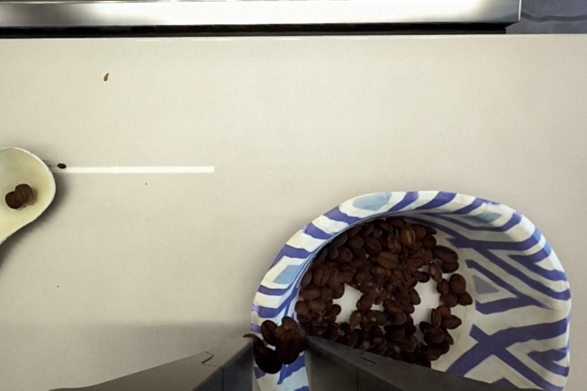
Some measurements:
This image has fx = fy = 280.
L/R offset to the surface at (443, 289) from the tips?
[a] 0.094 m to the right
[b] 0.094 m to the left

[a]

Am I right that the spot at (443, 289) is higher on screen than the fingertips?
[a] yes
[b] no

[a]

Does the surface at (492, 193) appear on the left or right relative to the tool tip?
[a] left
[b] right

[b]

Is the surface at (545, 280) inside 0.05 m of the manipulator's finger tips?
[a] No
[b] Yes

[a]

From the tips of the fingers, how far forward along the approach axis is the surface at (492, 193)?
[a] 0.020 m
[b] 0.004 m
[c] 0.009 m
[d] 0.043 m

[d]

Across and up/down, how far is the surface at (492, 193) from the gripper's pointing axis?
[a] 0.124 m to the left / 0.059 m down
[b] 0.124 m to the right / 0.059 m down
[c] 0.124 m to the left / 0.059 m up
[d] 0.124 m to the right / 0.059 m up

[d]

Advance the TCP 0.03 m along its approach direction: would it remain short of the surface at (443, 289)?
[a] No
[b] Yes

[b]

